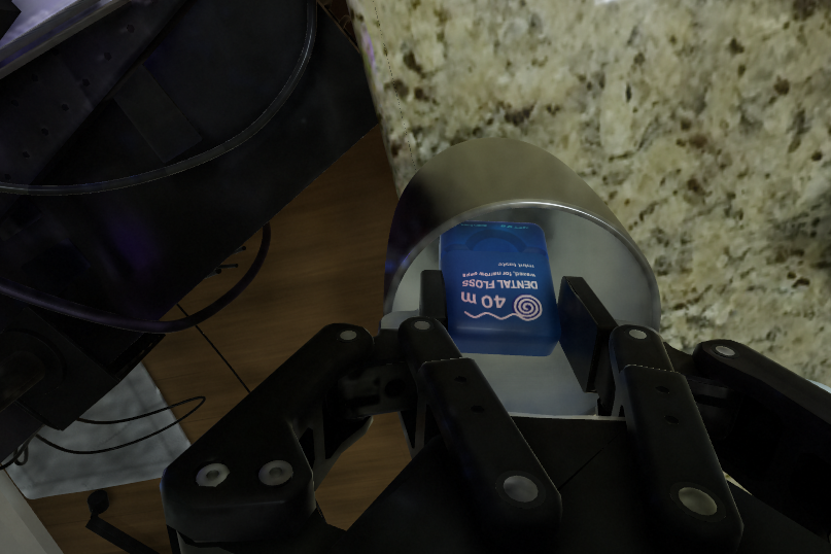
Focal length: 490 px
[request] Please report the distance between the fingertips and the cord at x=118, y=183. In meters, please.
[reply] 0.267
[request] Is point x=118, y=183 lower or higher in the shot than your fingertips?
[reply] higher
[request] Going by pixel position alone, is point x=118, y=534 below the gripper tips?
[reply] yes
